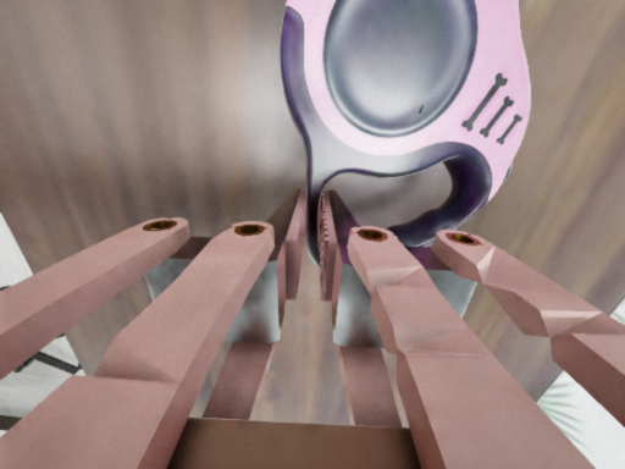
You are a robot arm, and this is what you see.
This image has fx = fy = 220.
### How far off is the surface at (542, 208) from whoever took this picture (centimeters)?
18.1 cm.

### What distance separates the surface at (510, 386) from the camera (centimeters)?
1.8 cm.

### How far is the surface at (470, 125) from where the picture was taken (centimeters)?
7.8 cm.

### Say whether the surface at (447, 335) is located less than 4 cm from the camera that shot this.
Yes.

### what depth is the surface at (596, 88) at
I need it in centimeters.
14.7 cm.

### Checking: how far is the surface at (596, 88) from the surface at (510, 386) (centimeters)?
24.6 cm.

